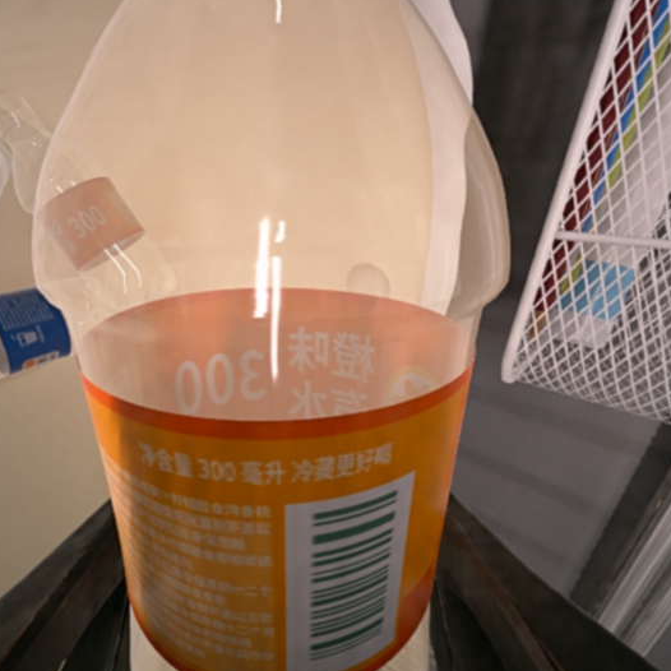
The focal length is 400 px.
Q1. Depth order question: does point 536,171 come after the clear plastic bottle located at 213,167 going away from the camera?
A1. Yes.

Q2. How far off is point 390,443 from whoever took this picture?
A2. 4.2 centimeters.

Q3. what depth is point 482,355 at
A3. 30.9 centimeters.

